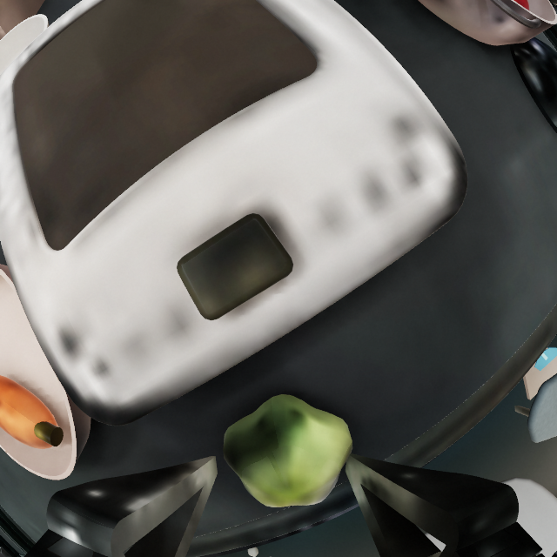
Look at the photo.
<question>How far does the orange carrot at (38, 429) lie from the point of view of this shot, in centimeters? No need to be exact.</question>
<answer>9 centimeters</answer>
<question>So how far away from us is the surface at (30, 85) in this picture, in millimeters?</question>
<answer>66 millimeters</answer>
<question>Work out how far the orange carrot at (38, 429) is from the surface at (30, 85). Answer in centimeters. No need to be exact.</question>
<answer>17 centimeters</answer>
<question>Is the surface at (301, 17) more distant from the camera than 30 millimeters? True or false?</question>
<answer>True</answer>
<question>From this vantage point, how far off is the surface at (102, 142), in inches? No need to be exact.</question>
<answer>3 inches</answer>
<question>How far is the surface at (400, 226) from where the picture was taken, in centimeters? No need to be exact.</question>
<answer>7 centimeters</answer>
